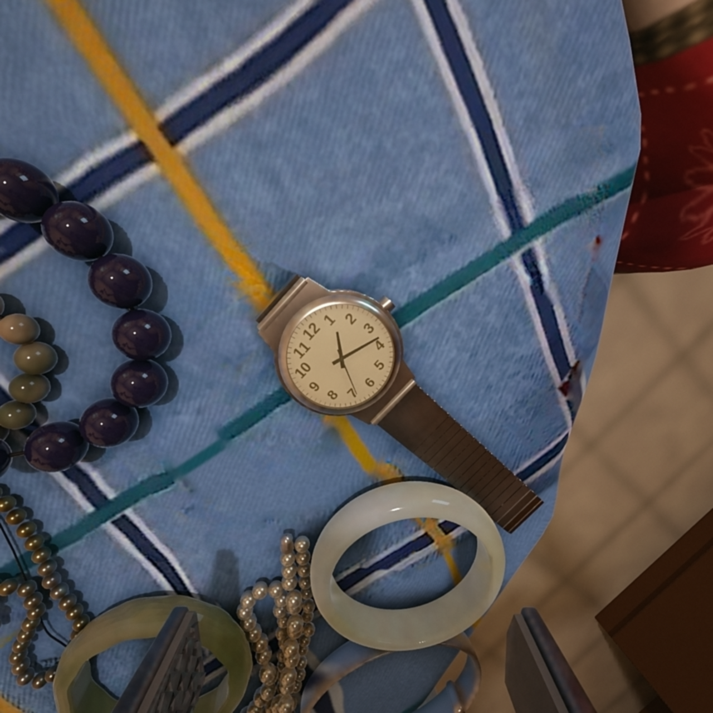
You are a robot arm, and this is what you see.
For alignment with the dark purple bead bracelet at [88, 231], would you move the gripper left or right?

That's left.

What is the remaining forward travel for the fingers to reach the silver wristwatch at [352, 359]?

About 2.6 cm along the axis.

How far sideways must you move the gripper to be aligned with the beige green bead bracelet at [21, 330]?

My estimate is 8.8 cm to the left.

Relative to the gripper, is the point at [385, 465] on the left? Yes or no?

no

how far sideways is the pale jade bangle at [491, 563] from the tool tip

It comes to 4.8 cm to the right.

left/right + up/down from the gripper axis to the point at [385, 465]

To center the point at [385, 465] on the tool axis, the gripper moves 1.1 cm to the right and 2.9 cm up.

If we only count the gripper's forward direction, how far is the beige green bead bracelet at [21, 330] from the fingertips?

The beige green bead bracelet at [21, 330] is 1.7 cm ahead.

